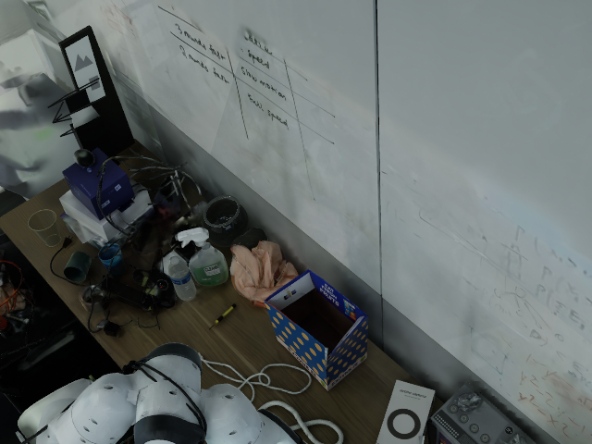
Input: What is the distance between the pink cloth at 249,278 and the blue box at 314,318, measured point to point? Reply in plain English.
Output: They're about 0.24 m apart.
Input: i need the depth for the pink cloth at 249,278
Reply in plain English.
Output: 2.39 m, roughly.
Input: What distance separates the blue box at 314,318 from the camera? Reply in plain English.
Output: Roughly 2.35 m.
Input: What's the z-distance of the dark round container at 216,220 from the camera? Reply in plain English.
Output: About 2.63 m.
Input: How long would a straight line from pixel 223,316 to the dark round container at 216,220 be? Reply in plain English.
Output: Approximately 0.40 m.
Input: What's farther from the viewpoint: pixel 0,423 or pixel 125,326? Reply in plain English.
Output: Pixel 0,423 is farther.
Input: distance camera pixel 223,316
Reply in plain English.
Output: Looks like 2.38 m.
